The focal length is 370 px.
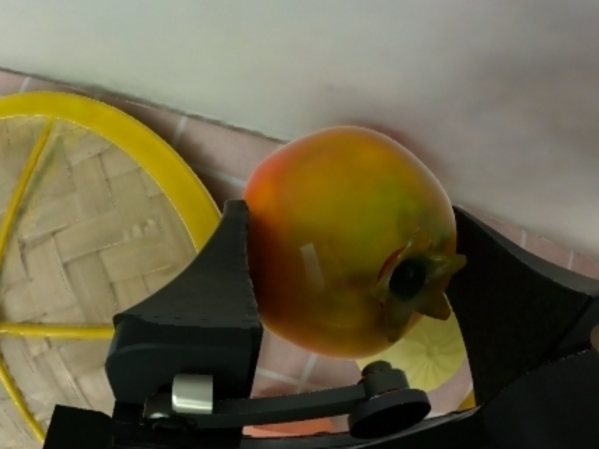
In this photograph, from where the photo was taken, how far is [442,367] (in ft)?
0.456

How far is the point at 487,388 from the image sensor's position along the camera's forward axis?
0.322ft

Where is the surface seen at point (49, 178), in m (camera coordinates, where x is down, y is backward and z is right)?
(-0.018, -0.127, -0.101)

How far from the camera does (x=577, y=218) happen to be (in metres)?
0.146

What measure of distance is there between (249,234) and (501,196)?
0.392 feet

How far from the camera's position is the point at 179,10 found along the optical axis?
79 mm

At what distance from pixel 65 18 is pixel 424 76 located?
0.361ft

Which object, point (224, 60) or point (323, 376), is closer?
point (224, 60)

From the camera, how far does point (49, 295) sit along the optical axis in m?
0.119

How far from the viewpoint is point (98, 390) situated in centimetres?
12.5

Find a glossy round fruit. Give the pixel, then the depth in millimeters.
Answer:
[388,248], 93 millimeters

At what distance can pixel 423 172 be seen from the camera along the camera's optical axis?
107 millimetres

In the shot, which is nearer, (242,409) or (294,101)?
(242,409)

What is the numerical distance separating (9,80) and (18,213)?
90 mm

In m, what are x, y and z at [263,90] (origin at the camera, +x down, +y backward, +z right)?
(-0.045, -0.120, -0.011)

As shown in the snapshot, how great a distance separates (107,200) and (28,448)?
12.7cm

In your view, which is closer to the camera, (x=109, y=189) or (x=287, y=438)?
(x=287, y=438)

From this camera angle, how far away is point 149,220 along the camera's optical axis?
0.137 metres
